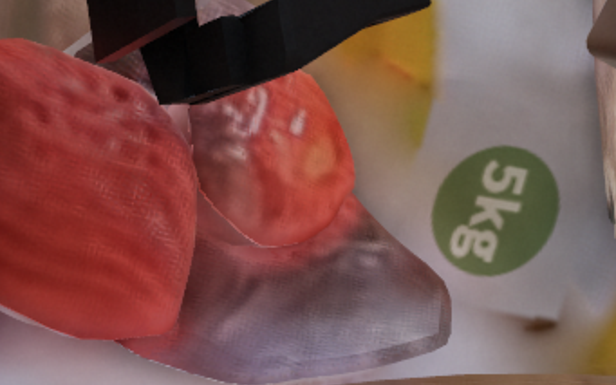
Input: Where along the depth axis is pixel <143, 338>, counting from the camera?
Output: The distance from the camera to pixel <143, 338> is 15.2 in.
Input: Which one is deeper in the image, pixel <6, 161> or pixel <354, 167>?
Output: From the camera's viewpoint, the farther of pixel <354, 167> and pixel <6, 161> is pixel <354, 167>.
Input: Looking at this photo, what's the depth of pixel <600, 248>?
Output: The depth of pixel <600, 248> is 16.3 in.
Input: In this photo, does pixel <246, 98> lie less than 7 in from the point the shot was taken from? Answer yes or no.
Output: No
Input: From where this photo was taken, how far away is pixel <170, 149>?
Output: Pixel <170, 149> is at a depth of 14.7 in.
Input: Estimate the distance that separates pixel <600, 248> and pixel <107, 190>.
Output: The real-world distance between pixel <600, 248> and pixel <107, 190> is approximately 7.6 in.
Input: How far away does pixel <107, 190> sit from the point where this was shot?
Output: The estimated depth of pixel <107, 190> from the camera is 14.2 in.
